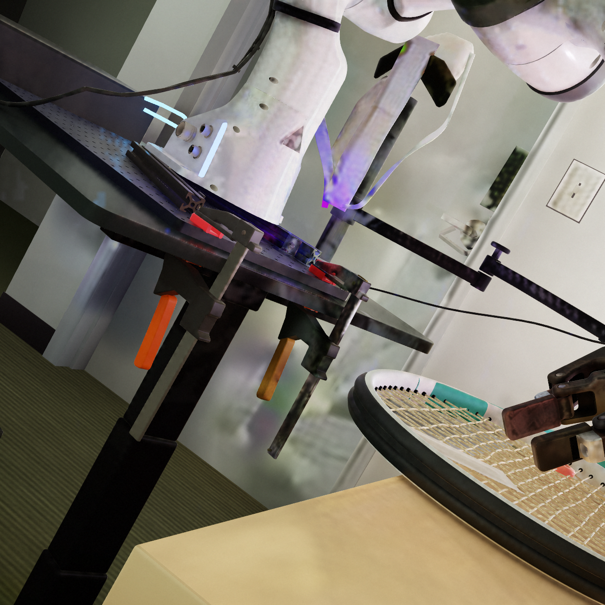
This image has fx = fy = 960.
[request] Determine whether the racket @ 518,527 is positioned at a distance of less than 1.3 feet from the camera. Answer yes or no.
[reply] No
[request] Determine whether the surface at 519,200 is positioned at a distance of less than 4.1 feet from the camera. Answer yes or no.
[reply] No
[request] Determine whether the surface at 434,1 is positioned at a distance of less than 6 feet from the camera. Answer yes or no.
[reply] Yes
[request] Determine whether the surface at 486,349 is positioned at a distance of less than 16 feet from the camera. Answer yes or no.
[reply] Yes
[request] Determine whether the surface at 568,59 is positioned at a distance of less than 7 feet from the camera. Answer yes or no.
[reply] Yes
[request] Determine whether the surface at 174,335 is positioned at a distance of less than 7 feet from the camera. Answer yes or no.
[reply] Yes
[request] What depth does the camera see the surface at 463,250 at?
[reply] ~8.3 feet
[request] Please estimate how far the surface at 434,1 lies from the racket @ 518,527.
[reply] ~2.5 feet
